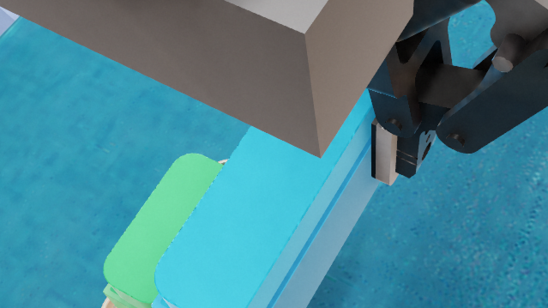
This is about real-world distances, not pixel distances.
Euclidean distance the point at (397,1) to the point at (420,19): 8 centimetres.
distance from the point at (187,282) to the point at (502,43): 10 centimetres.
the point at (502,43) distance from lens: 18 centimetres.
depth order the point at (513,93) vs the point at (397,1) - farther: The point at (513,93).
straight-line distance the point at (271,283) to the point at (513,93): 8 centimetres.
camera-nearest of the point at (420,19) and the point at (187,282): The point at (420,19).
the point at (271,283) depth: 22 centimetres.
